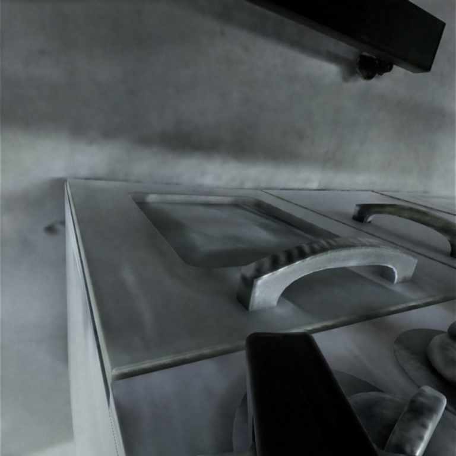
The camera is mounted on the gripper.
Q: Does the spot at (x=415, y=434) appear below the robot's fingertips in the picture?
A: yes
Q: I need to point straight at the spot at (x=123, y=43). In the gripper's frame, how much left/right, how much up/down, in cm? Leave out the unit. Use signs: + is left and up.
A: [+12.8, +20.0]
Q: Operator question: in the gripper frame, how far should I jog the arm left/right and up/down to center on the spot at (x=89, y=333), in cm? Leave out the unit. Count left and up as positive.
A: [+7.7, -3.2]
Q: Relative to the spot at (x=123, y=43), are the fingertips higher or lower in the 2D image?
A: lower
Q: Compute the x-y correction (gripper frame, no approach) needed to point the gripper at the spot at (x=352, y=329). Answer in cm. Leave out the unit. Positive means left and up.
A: [-4.6, -2.6]
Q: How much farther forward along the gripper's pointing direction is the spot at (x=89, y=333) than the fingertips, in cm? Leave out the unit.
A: 8.8
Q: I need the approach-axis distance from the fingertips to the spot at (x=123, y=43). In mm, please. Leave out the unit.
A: 326
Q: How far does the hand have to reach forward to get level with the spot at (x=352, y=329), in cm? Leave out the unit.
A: 7.8
